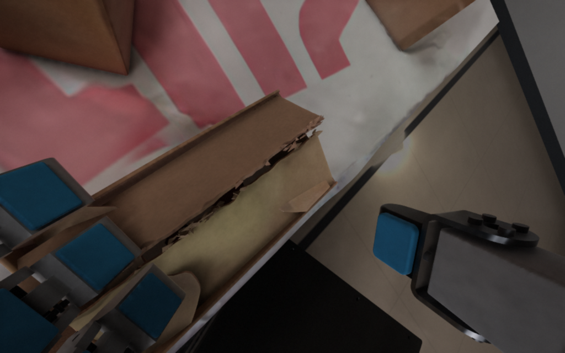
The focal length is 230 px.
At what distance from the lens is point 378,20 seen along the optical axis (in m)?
0.510

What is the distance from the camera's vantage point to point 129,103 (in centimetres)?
27.9

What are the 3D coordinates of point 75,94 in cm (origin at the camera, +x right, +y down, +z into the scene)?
(-23.5, -9.3, 25.7)

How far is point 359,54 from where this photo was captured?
1.549ft

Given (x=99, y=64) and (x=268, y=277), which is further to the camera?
(x=268, y=277)

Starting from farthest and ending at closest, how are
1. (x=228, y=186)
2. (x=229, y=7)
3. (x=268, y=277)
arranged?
(x=268, y=277)
(x=229, y=7)
(x=228, y=186)

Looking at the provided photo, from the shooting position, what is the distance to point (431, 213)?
1300 mm

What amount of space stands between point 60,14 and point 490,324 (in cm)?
32.6

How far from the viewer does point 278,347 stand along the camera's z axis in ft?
1.448

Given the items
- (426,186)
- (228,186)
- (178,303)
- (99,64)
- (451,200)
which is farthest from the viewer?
(451,200)

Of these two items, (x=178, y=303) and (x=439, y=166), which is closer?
(x=178, y=303)

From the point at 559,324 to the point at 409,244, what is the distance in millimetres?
39

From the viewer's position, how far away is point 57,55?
0.241m

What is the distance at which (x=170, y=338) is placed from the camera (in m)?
0.156

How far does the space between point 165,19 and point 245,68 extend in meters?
0.120

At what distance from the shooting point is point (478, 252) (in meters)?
0.069

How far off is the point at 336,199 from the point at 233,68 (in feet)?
2.549

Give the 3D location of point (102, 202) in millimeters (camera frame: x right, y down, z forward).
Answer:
(-134, 19, 168)

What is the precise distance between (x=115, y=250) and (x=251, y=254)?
0.106 meters

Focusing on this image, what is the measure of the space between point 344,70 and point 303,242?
663 millimetres

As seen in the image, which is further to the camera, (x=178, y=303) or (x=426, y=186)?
(x=426, y=186)

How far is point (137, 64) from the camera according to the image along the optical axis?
0.287 metres

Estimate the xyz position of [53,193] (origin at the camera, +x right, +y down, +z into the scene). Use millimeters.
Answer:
(-92, 7, 91)
